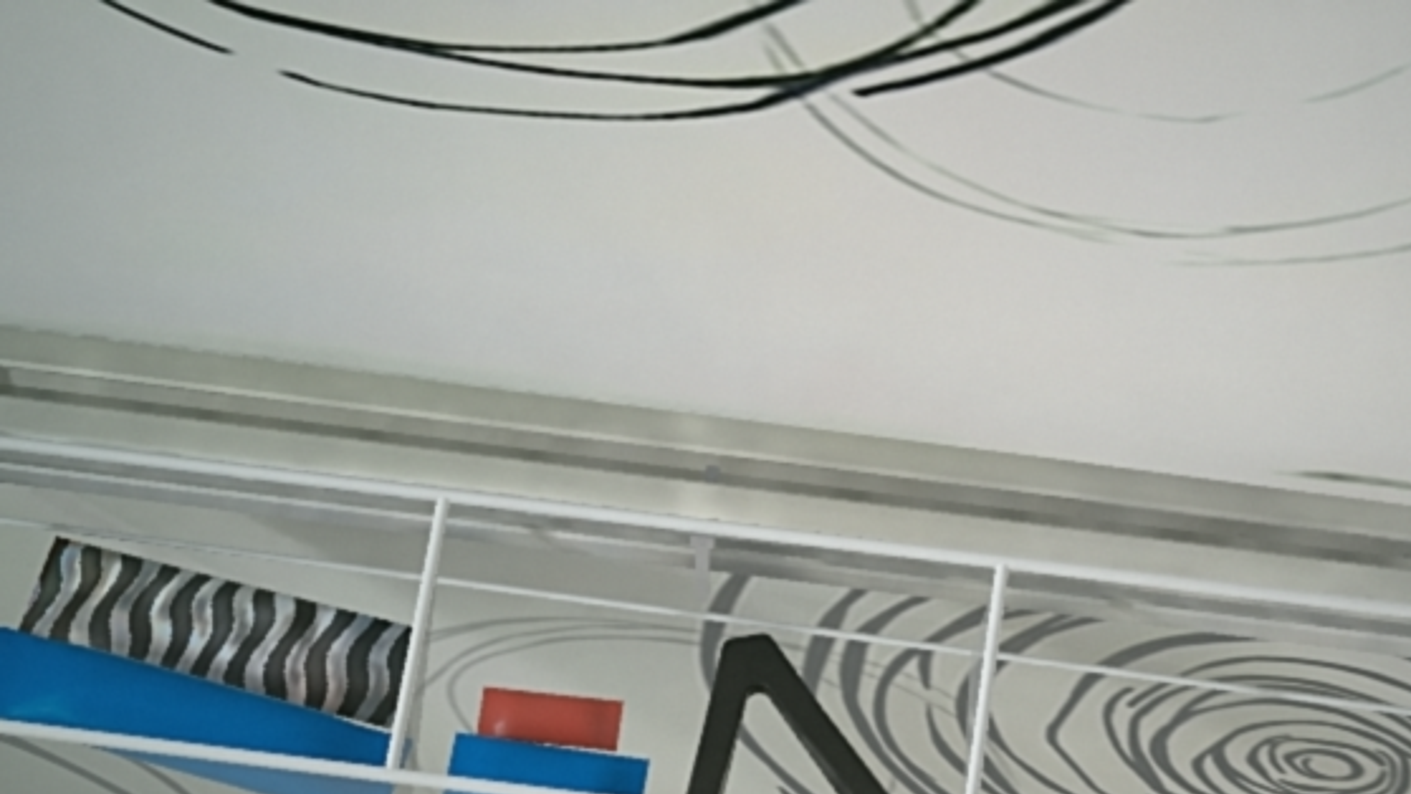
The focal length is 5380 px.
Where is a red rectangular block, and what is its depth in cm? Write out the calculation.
Pixel: (560, 714)
Endpoints: (481, 711), (619, 726)
Size in the image = √((619 - 481)² + (726 - 711)²) = 139 px
True size ≈ 3.6 cm
Depth = focal length × true size / size in the image = 5380 × 3.6 / 139 = 139.3 cm
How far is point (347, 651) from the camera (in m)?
1.37
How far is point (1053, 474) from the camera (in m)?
1.35
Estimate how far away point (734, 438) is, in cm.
135.5
